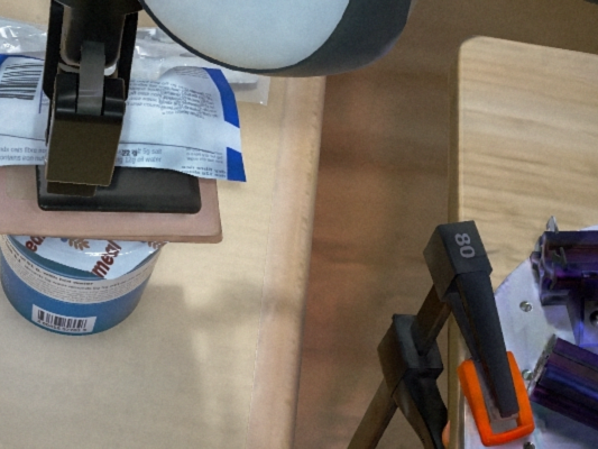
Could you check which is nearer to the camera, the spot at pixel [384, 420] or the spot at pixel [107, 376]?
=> The spot at pixel [107, 376]
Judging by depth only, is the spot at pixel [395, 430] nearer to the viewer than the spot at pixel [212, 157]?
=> Nope
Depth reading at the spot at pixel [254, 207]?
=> Roughly 96.6 cm
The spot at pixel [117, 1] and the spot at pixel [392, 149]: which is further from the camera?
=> The spot at pixel [392, 149]
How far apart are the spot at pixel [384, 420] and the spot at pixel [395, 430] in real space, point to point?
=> Roughly 76.4 cm
